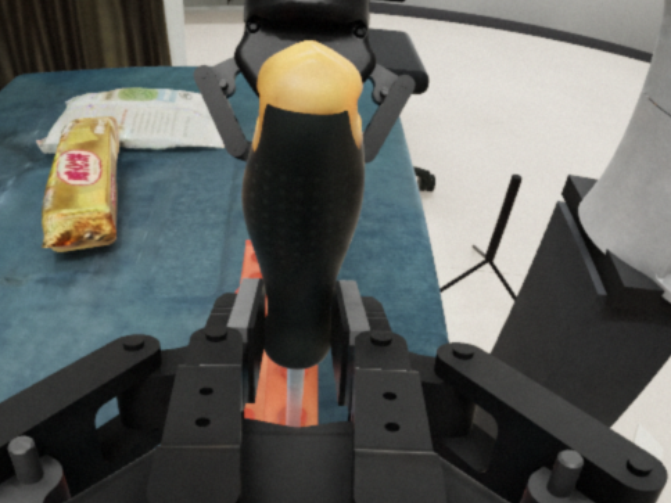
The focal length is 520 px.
Measured at the fingertips, my distance to the gold biscuit pack near (89,178) is 0.331 metres.
